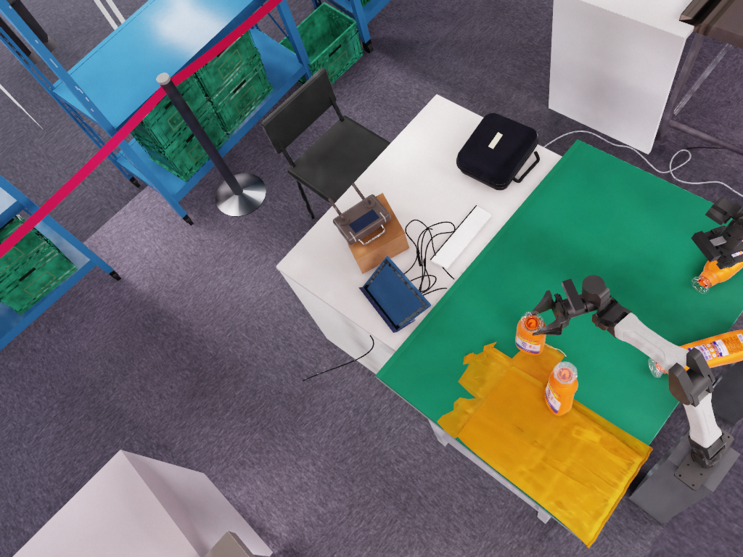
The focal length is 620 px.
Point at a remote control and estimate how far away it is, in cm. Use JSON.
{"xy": [362, 217], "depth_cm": 226.9}
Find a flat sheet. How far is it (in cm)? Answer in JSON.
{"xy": [570, 474], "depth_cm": 185.0}
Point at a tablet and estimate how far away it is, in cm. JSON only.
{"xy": [397, 294], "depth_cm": 216.3}
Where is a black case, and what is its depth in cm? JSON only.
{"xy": [494, 138], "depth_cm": 238.4}
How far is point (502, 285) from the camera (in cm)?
218.3
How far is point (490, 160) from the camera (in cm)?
234.3
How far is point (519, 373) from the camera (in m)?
2.020
